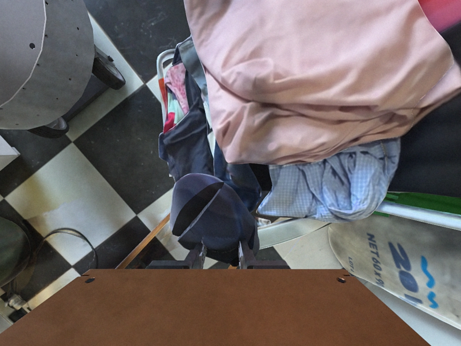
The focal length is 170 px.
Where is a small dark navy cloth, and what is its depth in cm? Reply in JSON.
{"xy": [223, 210], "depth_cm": 17.8}
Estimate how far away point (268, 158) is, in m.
0.26
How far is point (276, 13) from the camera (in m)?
0.23
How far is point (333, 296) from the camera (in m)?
0.08
